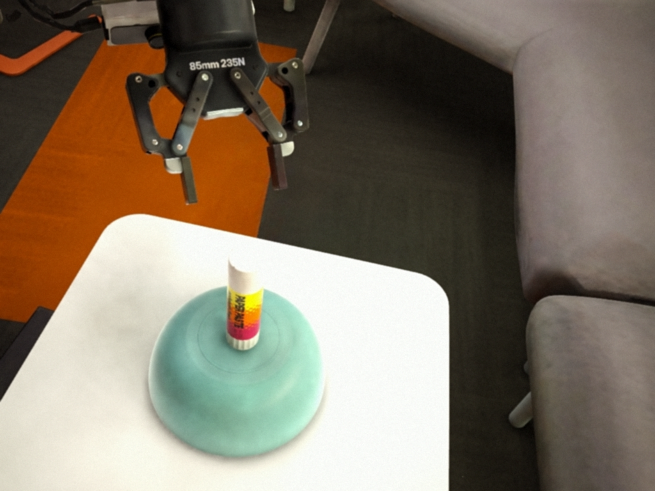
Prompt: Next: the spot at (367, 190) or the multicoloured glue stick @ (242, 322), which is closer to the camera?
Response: the multicoloured glue stick @ (242, 322)

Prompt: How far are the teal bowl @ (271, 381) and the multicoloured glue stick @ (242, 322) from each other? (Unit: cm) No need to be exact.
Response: 6cm

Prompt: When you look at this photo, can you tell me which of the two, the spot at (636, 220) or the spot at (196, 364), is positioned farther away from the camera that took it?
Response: the spot at (636, 220)

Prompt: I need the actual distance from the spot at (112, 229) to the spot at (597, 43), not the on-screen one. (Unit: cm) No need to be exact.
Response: 130cm

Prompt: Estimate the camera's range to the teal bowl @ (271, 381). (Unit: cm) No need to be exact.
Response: 54cm

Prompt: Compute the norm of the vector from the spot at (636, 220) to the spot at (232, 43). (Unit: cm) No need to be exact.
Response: 90cm

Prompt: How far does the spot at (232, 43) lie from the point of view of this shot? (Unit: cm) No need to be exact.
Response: 49cm

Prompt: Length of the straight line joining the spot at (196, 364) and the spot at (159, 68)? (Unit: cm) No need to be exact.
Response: 160cm

